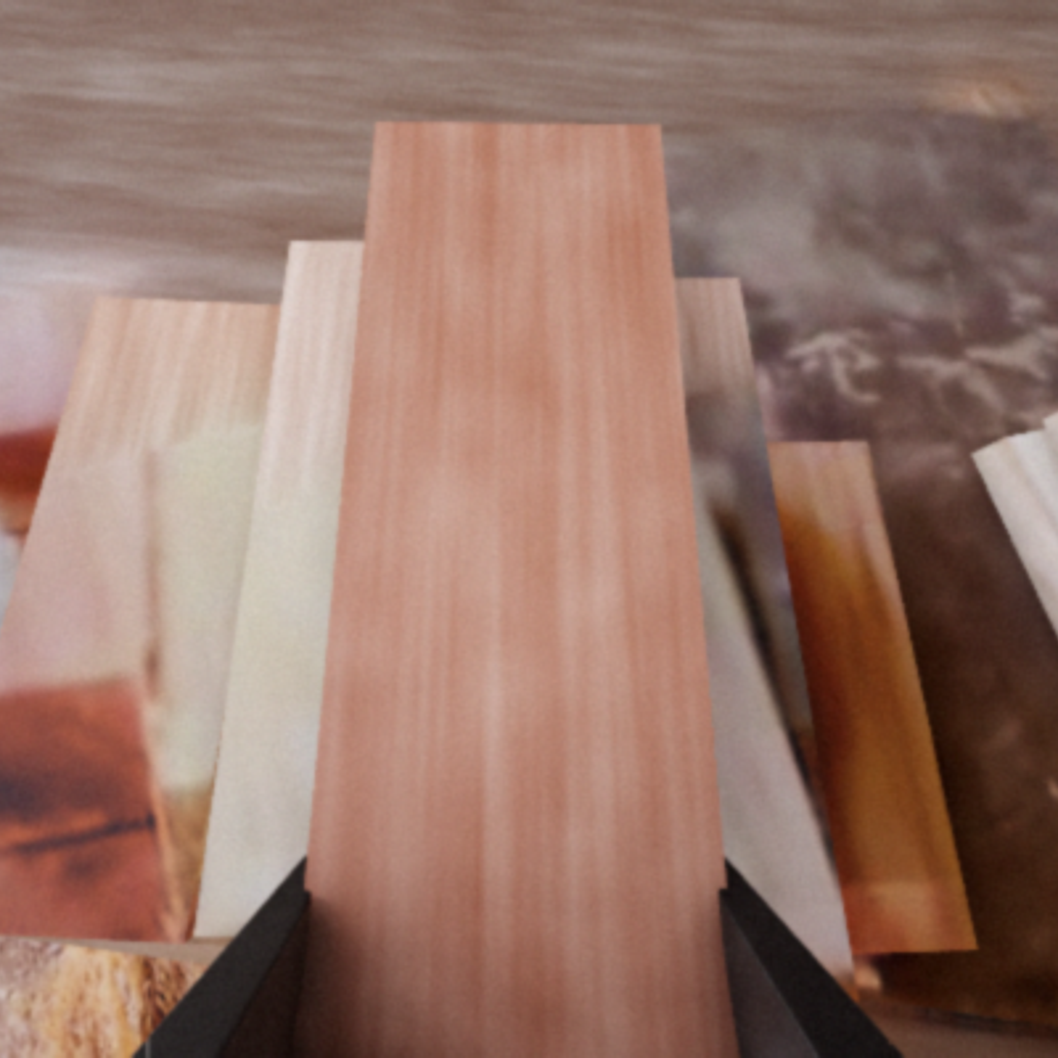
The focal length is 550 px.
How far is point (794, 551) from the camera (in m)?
0.235
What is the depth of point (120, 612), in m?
0.169
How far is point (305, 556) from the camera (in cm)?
15.3
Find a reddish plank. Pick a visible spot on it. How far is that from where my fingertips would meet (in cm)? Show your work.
Where the fingertips would meet: at (503, 870), depth ~ 10.5 cm
Reddish plank: at (559, 527), depth ~ 11.1 cm
Forward = object depth - fingertip depth = 11.1 - 10.5 = 0.6 cm
Right of the fingertips ~ 1.1 cm
Down from the fingertips ~ -6.6 cm
Straight-line distance = sqrt(forward**2 + right**2 + down**2) = sqrt(0.6**2 + 1.1**2 + (-6.6)**2) = 6.7 cm
